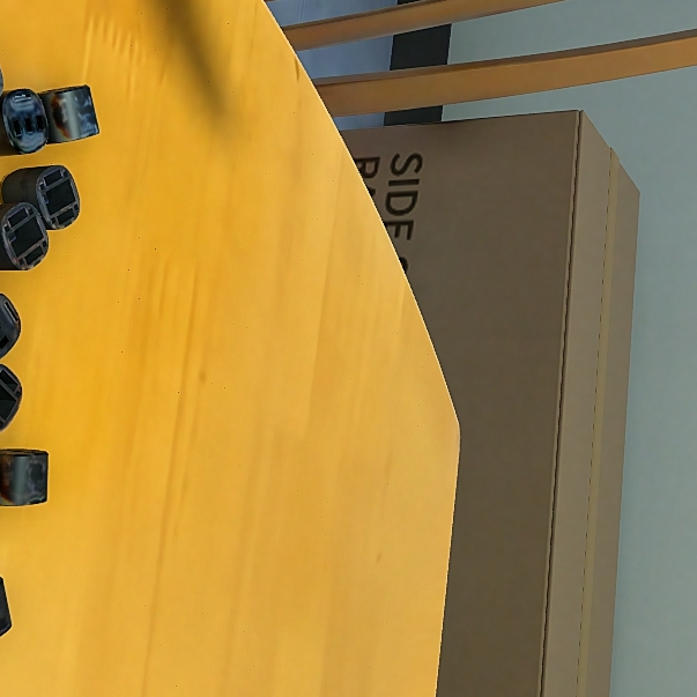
The photo places the wooden chair at (x=425, y=91) at a depth of ninety-four centimetres.
The vector from the black housing at (x=5, y=472) to the spot at (x=432, y=180) has a length of one hundred thirty-seven centimetres.
The scene depth at the black housing at (x=5, y=472) is twenty-five centimetres.
The distance of the spot at (x=634, y=609) from the wooden chair at (x=425, y=91) is about one hundred seventeen centimetres.
